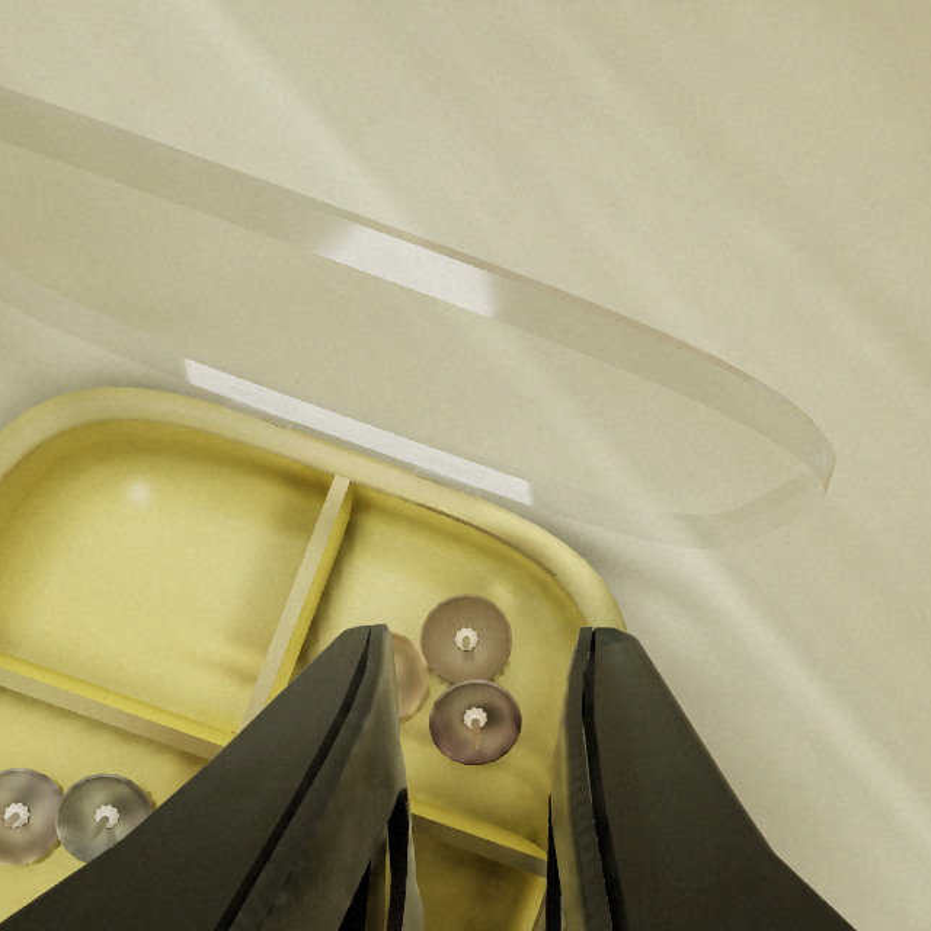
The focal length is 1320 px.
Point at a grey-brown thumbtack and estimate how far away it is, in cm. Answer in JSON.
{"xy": [482, 643], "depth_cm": 14.9}
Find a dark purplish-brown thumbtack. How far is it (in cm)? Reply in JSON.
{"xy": [473, 716], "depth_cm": 14.7}
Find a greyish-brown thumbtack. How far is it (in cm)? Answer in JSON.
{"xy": [25, 813], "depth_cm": 14.4}
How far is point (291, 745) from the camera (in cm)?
7.5
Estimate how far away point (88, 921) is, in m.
0.057
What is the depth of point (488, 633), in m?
0.149
